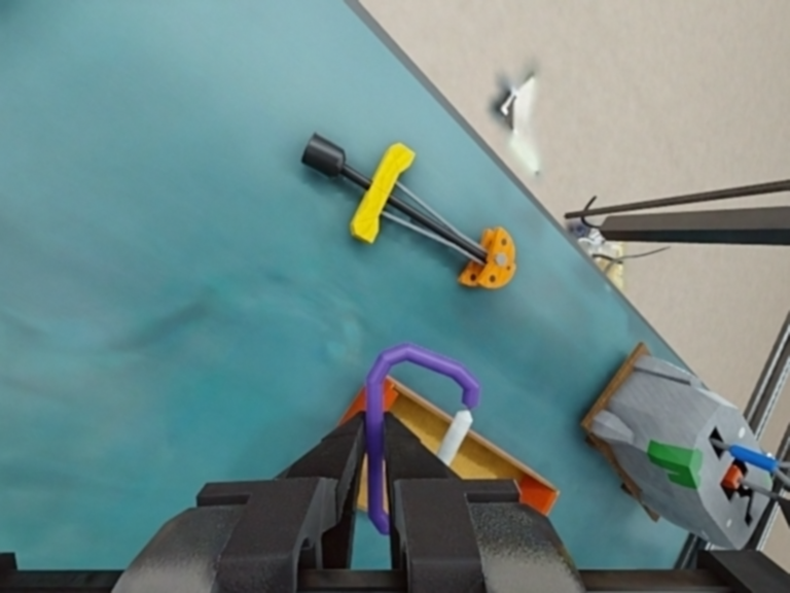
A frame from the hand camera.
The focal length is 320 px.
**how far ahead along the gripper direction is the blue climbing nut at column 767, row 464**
approximately 9.3 centimetres

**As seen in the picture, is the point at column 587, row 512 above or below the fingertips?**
below

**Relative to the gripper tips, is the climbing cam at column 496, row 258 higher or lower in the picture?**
higher

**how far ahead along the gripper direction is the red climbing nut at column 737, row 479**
approximately 13.1 centimetres

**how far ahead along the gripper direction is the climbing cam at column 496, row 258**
approximately 10.0 centimetres

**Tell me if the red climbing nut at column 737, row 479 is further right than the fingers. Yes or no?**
yes

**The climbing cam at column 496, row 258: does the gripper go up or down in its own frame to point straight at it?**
up

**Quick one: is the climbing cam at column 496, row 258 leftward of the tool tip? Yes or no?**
no

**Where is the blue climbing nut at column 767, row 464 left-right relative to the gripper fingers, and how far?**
right: 28.6 centimetres

